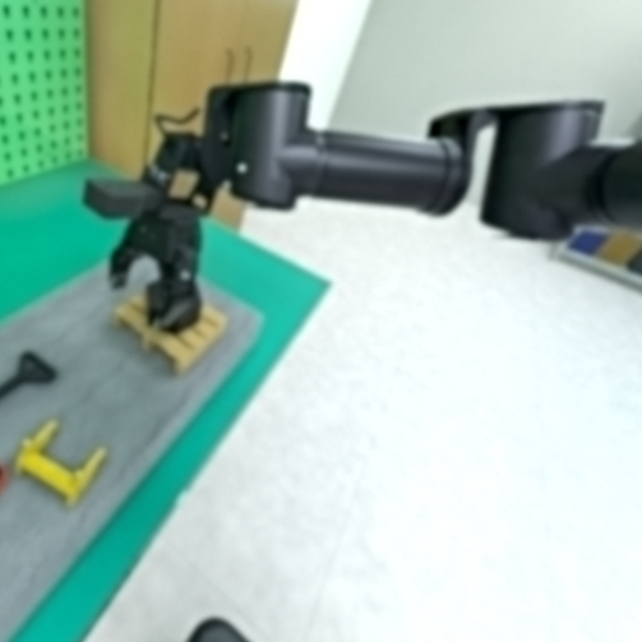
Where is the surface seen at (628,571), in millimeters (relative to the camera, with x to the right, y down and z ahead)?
(883, 755, 1888)

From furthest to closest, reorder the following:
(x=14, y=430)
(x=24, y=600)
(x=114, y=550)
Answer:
1. (x=114, y=550)
2. (x=14, y=430)
3. (x=24, y=600)

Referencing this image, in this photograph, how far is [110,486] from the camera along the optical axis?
442 millimetres

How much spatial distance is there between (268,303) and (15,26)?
2.916 feet

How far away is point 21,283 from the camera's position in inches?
24.93

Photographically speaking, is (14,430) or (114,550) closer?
(14,430)

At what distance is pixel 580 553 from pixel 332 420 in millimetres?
865

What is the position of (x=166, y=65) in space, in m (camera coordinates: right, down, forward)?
(-0.488, -0.799, 0.982)

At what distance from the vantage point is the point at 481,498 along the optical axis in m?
1.833

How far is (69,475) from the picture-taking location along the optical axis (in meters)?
0.408

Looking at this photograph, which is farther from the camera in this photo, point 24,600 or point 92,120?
point 92,120

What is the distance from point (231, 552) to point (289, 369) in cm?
75.0

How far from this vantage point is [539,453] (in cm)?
211.3

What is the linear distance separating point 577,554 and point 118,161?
208.8cm

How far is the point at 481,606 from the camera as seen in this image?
1562mm

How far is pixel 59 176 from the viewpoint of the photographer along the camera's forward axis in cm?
90.5

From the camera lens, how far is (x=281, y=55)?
164.3 centimetres
